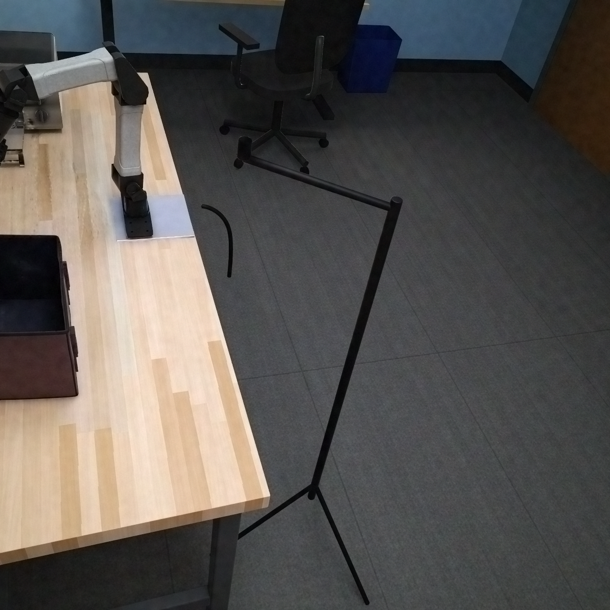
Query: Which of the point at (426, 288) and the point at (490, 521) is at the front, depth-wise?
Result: The point at (490, 521).
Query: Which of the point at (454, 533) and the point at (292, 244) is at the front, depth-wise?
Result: The point at (454, 533).
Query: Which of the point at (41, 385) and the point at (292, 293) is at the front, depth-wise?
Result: The point at (41, 385).
